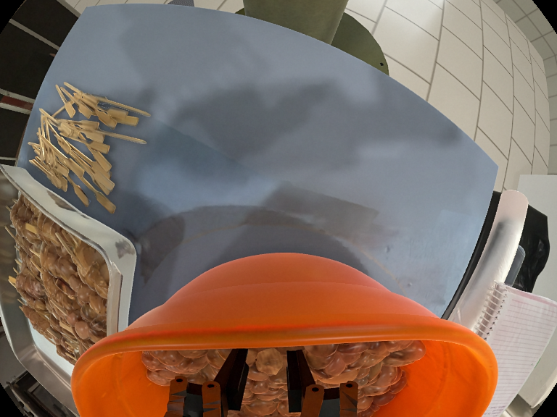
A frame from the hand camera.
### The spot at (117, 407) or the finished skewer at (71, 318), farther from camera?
finished skewer at (71, 318)

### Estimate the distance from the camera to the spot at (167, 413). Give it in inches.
2.7

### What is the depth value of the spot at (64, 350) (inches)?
7.9

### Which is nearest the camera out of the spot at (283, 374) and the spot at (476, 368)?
spot at (476, 368)

